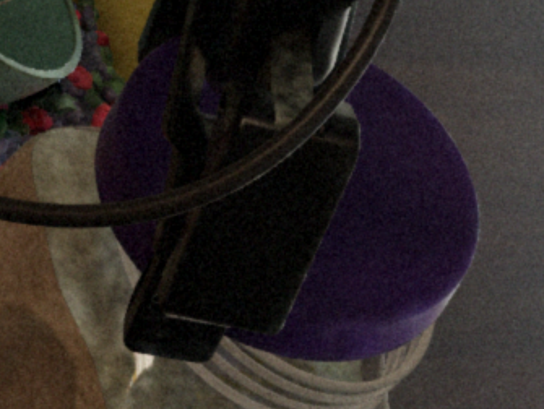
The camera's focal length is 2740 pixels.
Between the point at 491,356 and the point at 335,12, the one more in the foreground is the point at 335,12.
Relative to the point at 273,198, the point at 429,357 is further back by 0.382 meters.
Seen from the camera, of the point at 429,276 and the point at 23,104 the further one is the point at 23,104.
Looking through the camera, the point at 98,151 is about 0.656 meters away.
